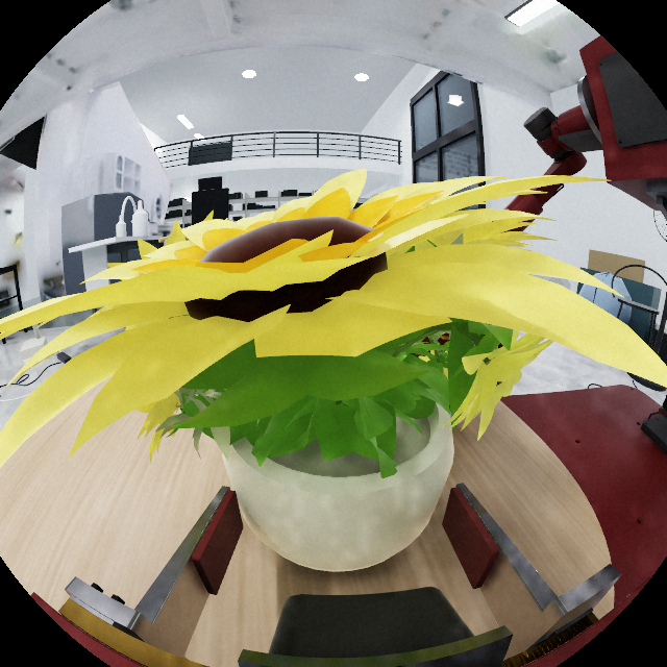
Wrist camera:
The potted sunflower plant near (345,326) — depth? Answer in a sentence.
The camera is 0.9 inches from the potted sunflower plant near (345,326).

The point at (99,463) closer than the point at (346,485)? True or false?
false

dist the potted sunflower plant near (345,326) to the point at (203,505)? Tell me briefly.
Roughly 6.8 inches.

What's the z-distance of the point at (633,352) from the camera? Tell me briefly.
0.4 inches.

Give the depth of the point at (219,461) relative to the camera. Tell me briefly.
About 6.8 inches.

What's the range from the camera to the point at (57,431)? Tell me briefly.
Roughly 6.2 inches.

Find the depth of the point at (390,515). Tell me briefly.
Somewhere near 3.1 inches.

